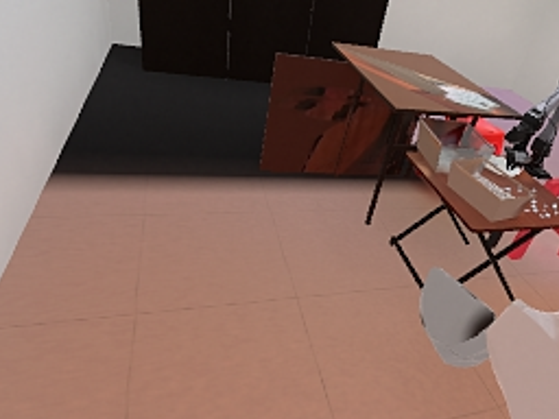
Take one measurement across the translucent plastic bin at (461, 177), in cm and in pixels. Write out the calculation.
Real size ≈ 32.5 cm
Edge pixels: (451, 163), (521, 213)
Apparent size = √((521 - 451)² + (213 - 163)²) = 86 px
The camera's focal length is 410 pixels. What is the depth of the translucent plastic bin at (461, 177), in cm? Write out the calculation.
Depth = focal length × real size / apparent size = 410 × 32.5 / 86 = 154.9 cm
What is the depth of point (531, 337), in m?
1.227
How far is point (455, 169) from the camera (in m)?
1.643
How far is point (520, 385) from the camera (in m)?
1.079
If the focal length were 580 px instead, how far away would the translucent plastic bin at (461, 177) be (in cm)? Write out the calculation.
Depth = focal length × real size / apparent size = 580 × 32.5 / 86 = 219.2 cm
